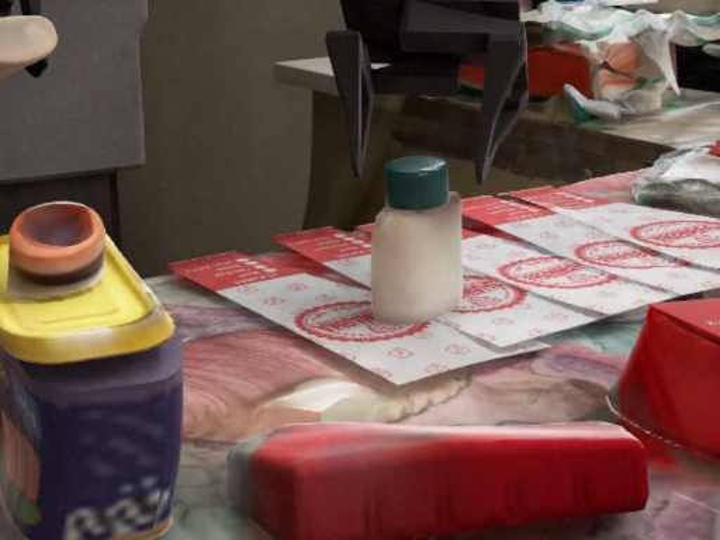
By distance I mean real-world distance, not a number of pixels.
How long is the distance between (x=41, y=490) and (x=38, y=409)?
0.035 m

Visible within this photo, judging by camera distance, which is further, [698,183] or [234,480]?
[698,183]

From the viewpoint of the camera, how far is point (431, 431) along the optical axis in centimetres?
56.9

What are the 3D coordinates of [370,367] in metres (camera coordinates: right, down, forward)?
(0.005, 0.050, 0.701)

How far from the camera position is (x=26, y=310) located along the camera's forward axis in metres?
0.530

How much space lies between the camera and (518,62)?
0.761 meters

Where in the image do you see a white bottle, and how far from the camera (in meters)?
(415, 273), 0.760 meters

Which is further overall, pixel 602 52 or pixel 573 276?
pixel 602 52

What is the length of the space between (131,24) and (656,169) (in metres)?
0.458

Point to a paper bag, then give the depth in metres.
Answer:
(490, 300), 0.814 metres

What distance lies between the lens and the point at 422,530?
52.7cm

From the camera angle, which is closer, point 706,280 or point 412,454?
point 412,454

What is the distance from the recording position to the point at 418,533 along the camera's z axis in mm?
527

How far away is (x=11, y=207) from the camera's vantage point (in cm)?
117.7

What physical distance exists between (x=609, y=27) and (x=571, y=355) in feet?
2.415

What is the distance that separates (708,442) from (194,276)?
0.372m

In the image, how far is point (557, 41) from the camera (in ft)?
4.644

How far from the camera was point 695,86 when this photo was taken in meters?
1.654

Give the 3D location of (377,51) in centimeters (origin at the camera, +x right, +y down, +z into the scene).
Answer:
(1.1, -13.2, 83.1)
